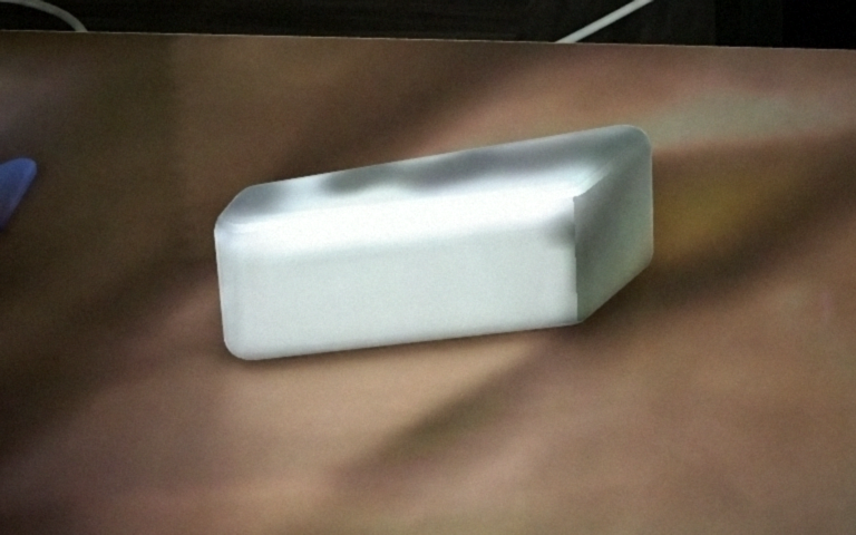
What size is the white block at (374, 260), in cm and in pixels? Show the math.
True size ~ 8.1 cm
Edges: (219, 286), (653, 215)
Size in pixels = sqrt((653 - 219)**2 + (286 - 215)**2) = 440 px
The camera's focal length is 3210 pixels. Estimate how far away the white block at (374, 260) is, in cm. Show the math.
Distance from the camera = focal length * true size / size in pixels = 3210 * 8.1 / 440 = 59.1 cm
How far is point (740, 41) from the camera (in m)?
1.43
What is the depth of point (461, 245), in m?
0.56
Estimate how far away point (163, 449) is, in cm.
54.4
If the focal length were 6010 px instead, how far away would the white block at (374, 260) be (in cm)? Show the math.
Distance from the camera = focal length * true size / size in pixels = 6010 * 8.1 / 440 = 110.6 cm
